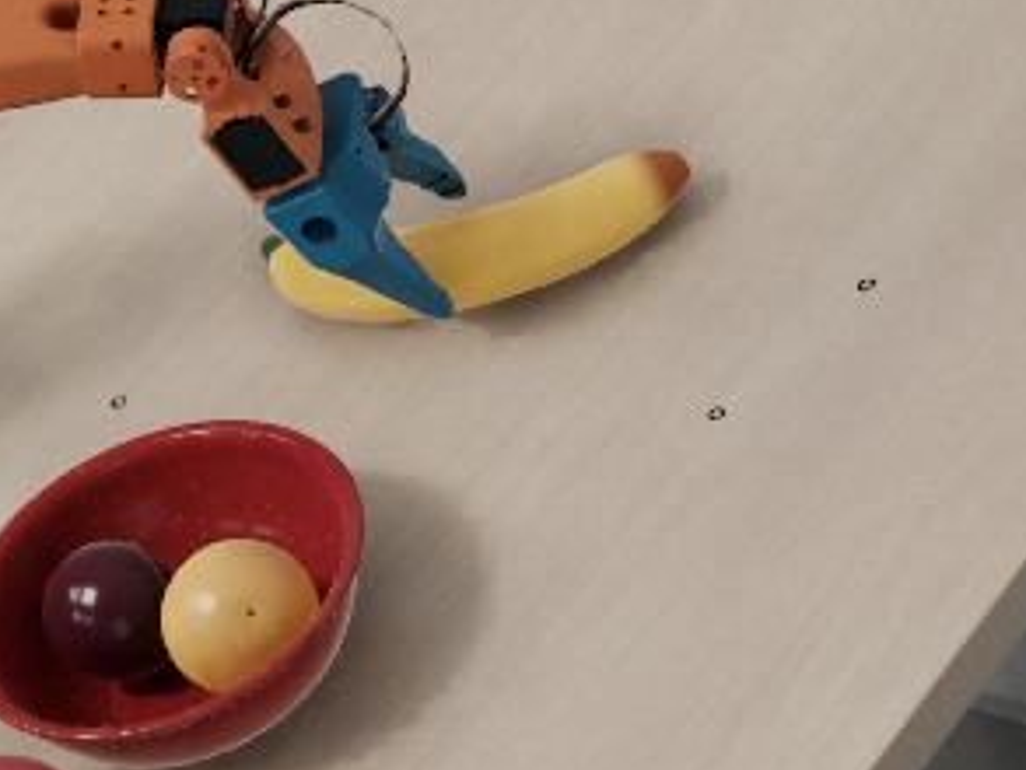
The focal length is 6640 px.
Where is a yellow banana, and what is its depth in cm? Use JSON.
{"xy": [593, 225], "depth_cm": 260.2}
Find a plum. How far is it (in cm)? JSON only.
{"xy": [96, 635], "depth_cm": 249.8}
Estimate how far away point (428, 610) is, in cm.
251.0
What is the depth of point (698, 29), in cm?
270.7
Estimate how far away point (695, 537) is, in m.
2.489
